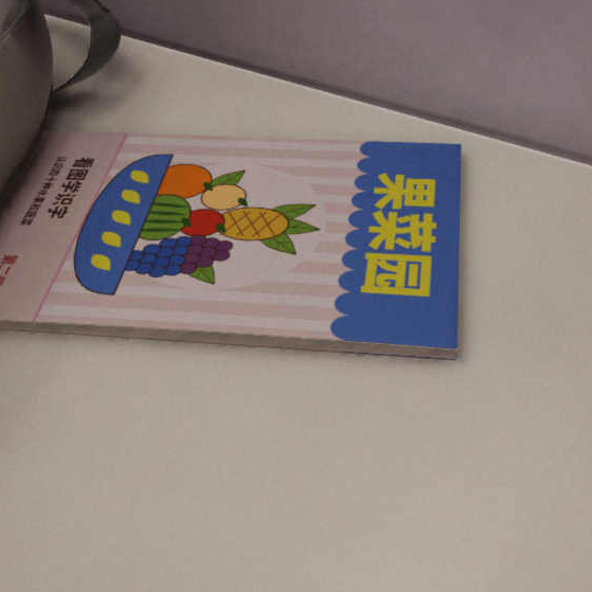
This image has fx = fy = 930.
deeper of the surface at (76, 470) and the surface at (310, 69): The surface at (310, 69).
the surface at (256, 218) z distance from camera: 16 inches.
spatial distance the surface at (310, 69) to the surface at (256, 218): 5 inches.
est. distance the surface at (285, 401) to the surface at (549, 432): 4 inches.
real distance the surface at (562, 148) to the surface at (256, 356): 8 inches.
camera proximity the surface at (562, 148) vs the surface at (256, 356): The surface at (256, 356).
the surface at (285, 401) depth (from camera): 13 inches.
